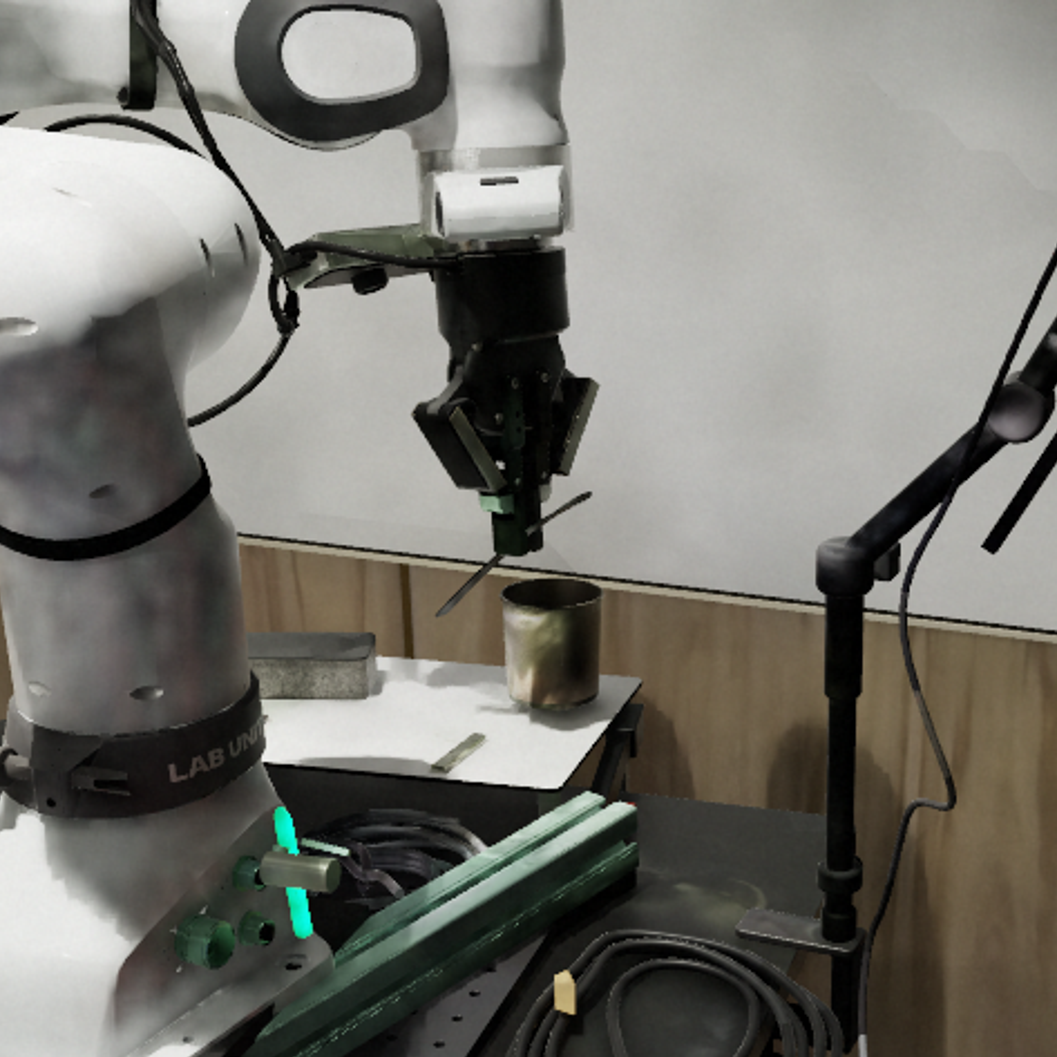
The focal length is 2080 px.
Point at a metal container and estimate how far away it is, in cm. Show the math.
Position in the image: (541, 653)
Opposite edges: (505, 644), (601, 644)
Size in pixels = 601 - 505 = 96 px
Physical size ≈ 6.1 cm
Distance from the camera = focal length * physical size / size in pixels = 2080 * 6.1 / 96 = 132.2 cm
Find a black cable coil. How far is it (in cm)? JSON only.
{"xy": [564, 997], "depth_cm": 107.2}
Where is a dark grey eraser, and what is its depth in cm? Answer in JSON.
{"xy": [309, 678], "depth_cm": 133.1}
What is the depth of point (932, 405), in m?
1.520
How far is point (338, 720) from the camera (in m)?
1.303
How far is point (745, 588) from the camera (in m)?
1.628
